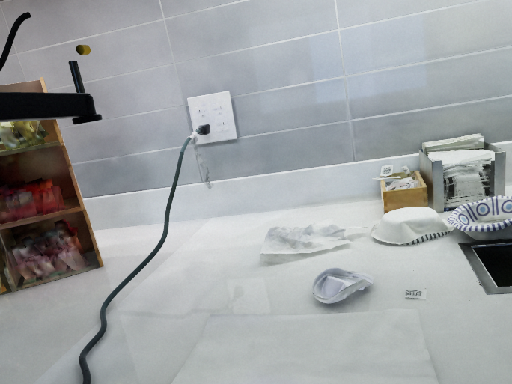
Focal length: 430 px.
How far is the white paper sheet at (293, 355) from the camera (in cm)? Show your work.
Actual size ≈ 28.0 cm
Endpoints: (187, 359), (428, 351)
Size in pixels = √((428 - 187)² + (359 - 351)²) = 241 px
Depth = focal length × actual size / size in pixels = 430 × 28.0 / 241 = 50.0 cm
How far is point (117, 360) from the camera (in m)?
0.559
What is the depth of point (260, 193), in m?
1.135
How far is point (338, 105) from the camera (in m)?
1.041
